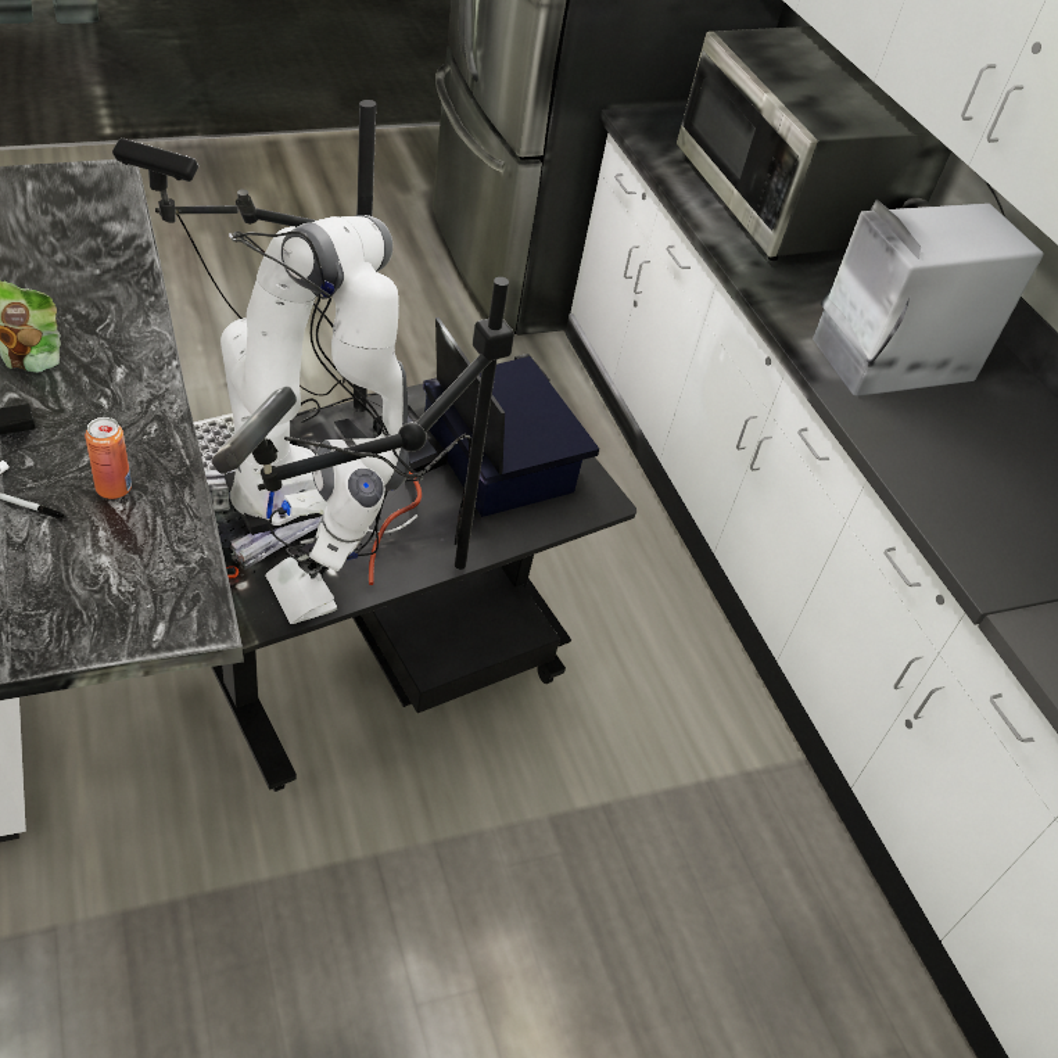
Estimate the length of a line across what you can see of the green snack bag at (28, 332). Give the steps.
True size ~ 20.9 cm
Endpoints: (6, 281), (45, 370)
Size in the image = sqrt((45 - 6)**2 + (370 - 281)**2) = 97 px
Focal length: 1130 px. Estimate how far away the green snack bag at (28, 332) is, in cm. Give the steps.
Distance = focal length * true size / size in the image = 1130 * 20.9 / 97 = 243.5 cm
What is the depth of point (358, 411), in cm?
269.1
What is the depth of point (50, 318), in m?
2.278
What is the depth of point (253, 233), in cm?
186.0
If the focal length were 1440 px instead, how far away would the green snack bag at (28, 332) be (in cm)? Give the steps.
Distance = focal length * true size / size in the image = 1440 * 20.9 / 97 = 310.3 cm
